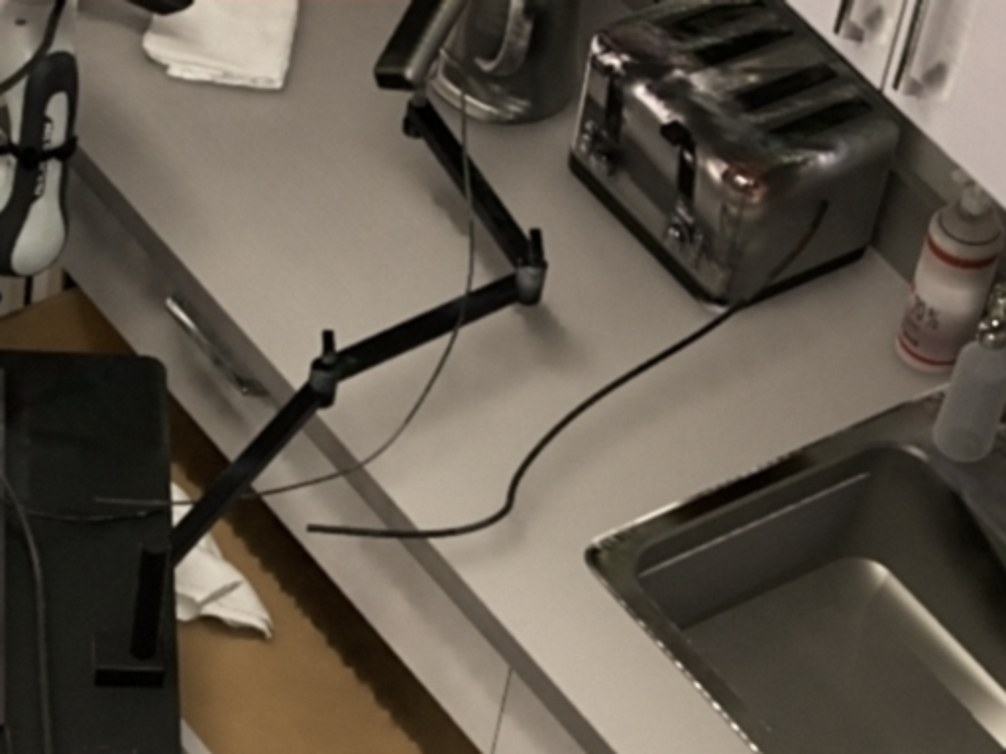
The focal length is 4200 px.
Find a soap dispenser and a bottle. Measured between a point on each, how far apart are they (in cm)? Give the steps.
Soap dispenser: at (973, 434), depth ≈ 405.1 cm
Bottle: at (967, 222), depth ≈ 403.0 cm
Difference across the image ≈ 20.2 cm
Depth difference = 405.1 − 403.0 = 2.1 cm
Distance = √(difference across the image² + depth difference²) = √(20.2² + 2.1²) = 20.3 cm
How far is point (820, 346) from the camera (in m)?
4.17
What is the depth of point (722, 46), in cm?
418.3
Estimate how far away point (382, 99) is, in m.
4.36
